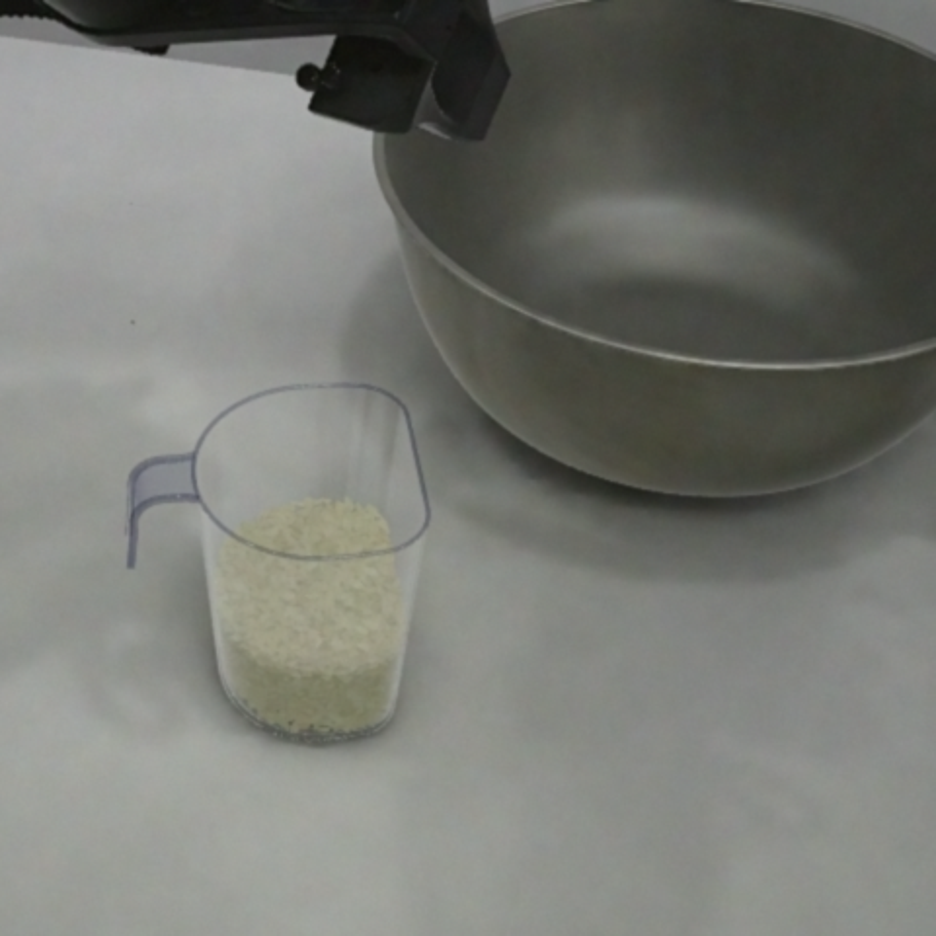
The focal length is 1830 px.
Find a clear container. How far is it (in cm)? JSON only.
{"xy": [338, 654], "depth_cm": 49.2}
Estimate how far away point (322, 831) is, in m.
0.50
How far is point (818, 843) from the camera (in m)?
0.50
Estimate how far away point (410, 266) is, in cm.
57.7
